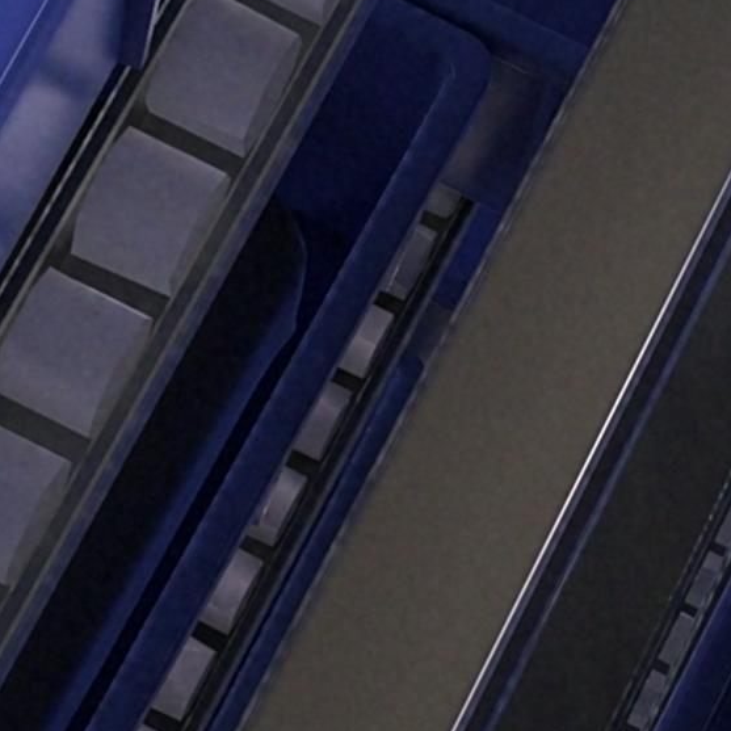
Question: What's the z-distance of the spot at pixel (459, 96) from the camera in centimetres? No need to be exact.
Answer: 125

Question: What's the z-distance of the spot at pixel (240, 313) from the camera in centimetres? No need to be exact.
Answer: 129

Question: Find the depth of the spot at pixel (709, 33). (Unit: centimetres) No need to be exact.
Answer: 81

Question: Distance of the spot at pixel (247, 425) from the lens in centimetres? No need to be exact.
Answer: 139

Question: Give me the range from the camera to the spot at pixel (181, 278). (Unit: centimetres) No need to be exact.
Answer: 82

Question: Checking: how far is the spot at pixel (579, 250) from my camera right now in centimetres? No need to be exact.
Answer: 79

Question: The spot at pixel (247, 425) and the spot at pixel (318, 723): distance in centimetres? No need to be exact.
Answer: 64

